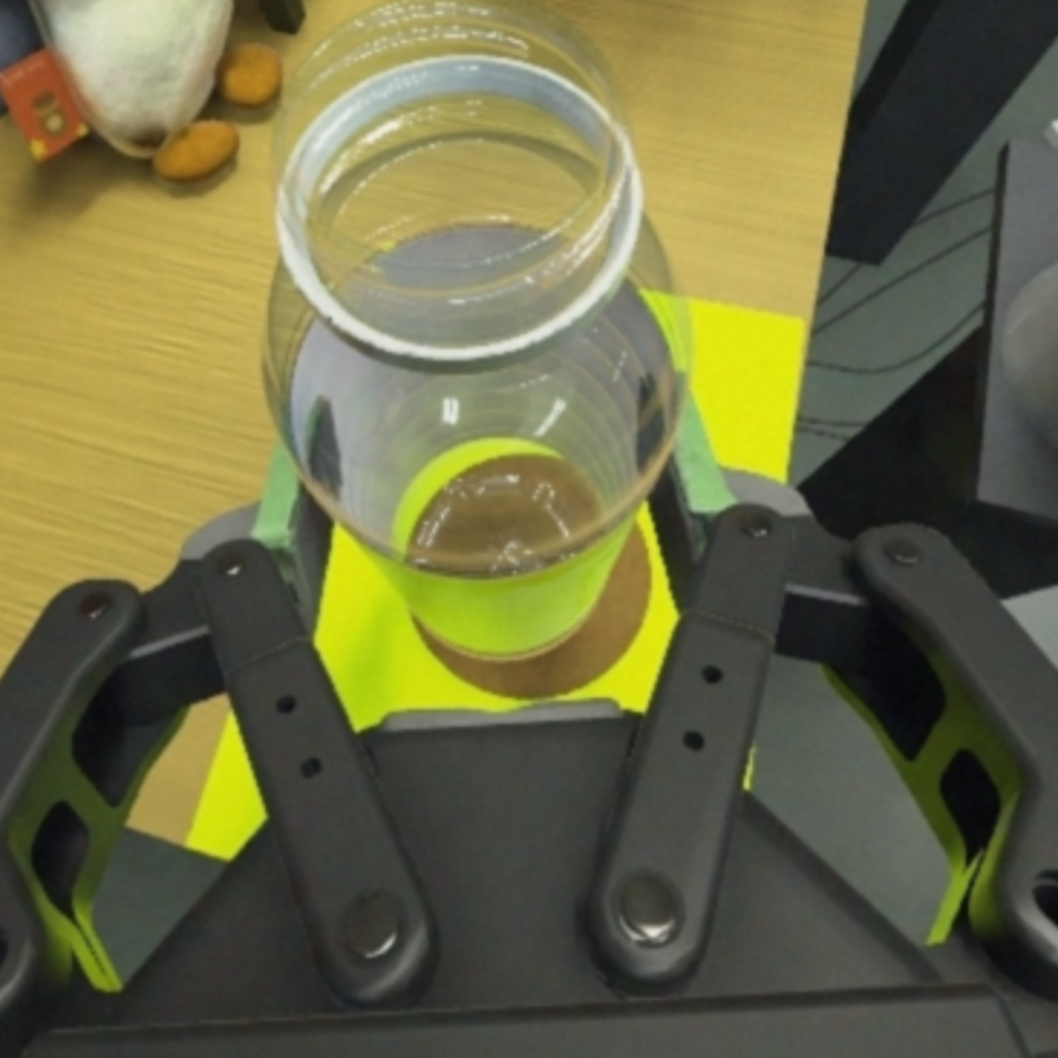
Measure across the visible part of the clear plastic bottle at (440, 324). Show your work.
True size ~ 5.7 cm
Opposite edges: (263, 324), (691, 324)
Size in the image = 691 - 263 = 428 px
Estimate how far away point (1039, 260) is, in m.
0.458
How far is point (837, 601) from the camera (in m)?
0.111
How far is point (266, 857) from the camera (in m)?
0.086
